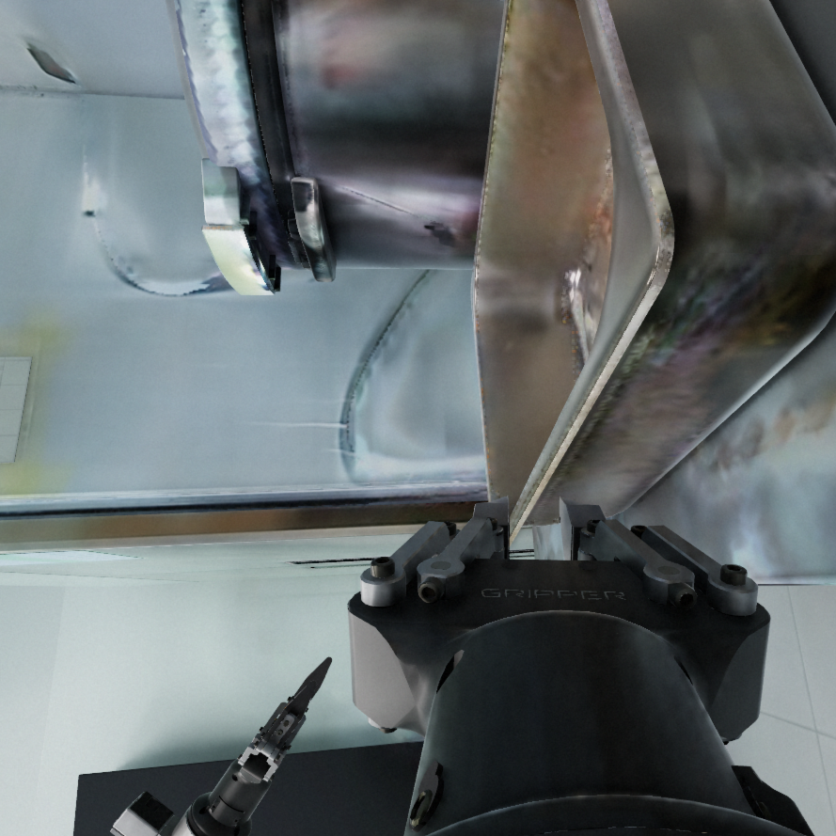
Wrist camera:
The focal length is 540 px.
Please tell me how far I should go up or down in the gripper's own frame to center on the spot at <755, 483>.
0.005 metres up
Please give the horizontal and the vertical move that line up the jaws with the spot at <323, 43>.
0.160 metres to the left / 0.299 metres up
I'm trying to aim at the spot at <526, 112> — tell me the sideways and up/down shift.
0.001 metres to the left / 0.213 metres up
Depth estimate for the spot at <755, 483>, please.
0.243 metres
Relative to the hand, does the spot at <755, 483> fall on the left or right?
right
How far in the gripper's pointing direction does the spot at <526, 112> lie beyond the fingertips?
0.158 metres
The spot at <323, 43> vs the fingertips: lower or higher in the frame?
higher
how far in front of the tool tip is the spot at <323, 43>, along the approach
0.249 metres
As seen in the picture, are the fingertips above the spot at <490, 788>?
yes
